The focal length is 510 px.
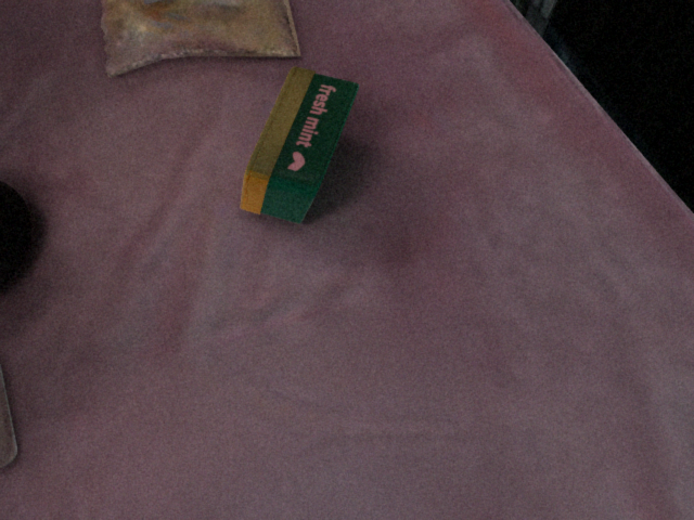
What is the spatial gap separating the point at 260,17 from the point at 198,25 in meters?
0.05

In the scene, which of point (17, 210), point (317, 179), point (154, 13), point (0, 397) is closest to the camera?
point (317, 179)

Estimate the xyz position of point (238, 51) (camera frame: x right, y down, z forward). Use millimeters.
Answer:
(-84, -161, 392)

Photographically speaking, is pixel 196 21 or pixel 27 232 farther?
pixel 196 21

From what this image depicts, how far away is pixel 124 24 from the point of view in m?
0.40

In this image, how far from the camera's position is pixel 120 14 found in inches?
15.81

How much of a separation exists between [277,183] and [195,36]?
183 mm

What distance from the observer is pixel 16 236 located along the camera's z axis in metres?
0.34

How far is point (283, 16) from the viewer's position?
1.311 ft

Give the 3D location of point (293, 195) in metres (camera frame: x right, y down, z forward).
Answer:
(-0.031, -0.037, 0.294)

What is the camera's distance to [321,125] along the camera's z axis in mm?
292

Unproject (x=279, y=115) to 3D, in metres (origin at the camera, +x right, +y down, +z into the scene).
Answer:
(-0.039, -0.084, 0.295)

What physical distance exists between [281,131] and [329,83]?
0.04 meters

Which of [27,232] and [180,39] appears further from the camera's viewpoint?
[180,39]

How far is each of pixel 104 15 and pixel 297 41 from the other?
161 millimetres

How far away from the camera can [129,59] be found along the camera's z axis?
39.8cm

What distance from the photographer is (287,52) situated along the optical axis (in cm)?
39.2

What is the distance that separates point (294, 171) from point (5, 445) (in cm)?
24.1

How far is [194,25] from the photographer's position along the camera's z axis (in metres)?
0.39

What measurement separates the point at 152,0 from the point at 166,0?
0.01m

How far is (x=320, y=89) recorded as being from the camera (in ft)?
0.99

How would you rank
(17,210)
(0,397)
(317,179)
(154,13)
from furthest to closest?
(154,13) > (17,210) > (0,397) > (317,179)
